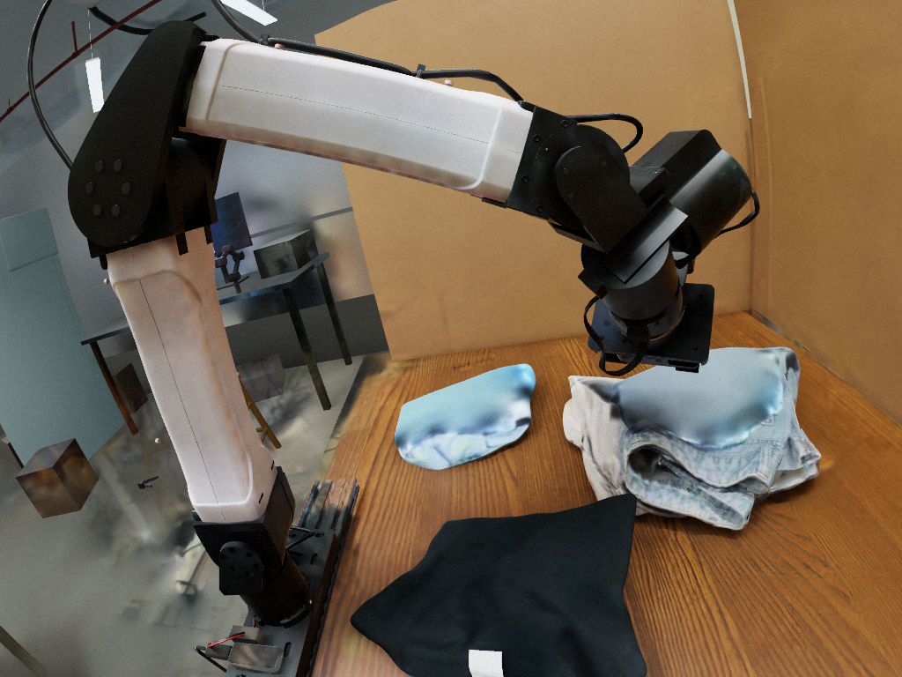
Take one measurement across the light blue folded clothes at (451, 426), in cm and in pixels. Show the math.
Real size ≈ 20.3 cm
Opposite edges: (397, 447), (531, 397)
Size in pixels = √((531 - 397)² + (447 - 397)²) = 143 px
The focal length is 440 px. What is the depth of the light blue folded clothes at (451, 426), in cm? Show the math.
Distance from the camera = focal length × real size / size in pixels = 440 × 20.3 / 143 = 62.5 cm
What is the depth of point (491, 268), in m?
0.804
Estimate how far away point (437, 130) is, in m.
0.203
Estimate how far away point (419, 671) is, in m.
0.291
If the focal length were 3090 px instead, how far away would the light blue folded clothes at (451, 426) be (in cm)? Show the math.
Distance from the camera = focal length × real size / size in pixels = 3090 × 20.3 / 143 = 438.7 cm
